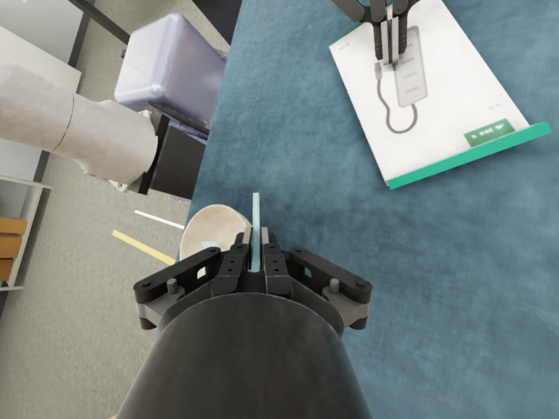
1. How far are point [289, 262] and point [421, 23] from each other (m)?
~0.285 m
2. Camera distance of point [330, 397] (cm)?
~5.2 cm
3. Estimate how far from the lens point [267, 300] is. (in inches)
~2.9 in
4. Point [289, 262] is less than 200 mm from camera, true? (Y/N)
Y
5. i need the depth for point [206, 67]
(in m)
~0.575 m
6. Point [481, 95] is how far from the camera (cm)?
~22.2 cm
